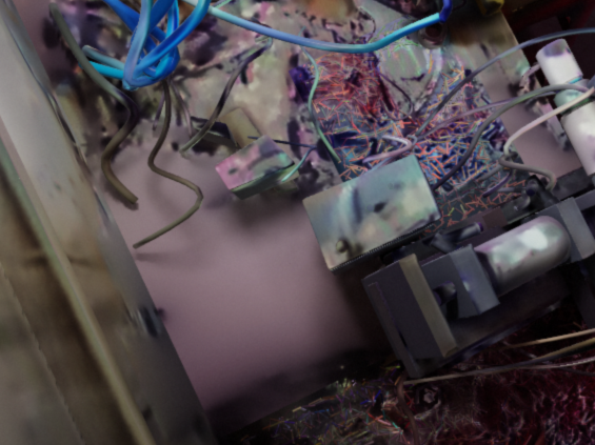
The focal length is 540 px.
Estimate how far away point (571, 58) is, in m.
0.473
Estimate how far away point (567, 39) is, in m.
1.189
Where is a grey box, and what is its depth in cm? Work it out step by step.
Location: (372, 211)
Edges: (317, 238), (432, 190)
Apparent span = √((432 - 317)² + (238 - 190)²) = 125 px
Actual span ≈ 11.0 cm
Distance from the camera = focal length · actual span / apparent span = 540 · 11.0 / 125 = 47.5 cm
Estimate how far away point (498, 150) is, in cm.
65.8
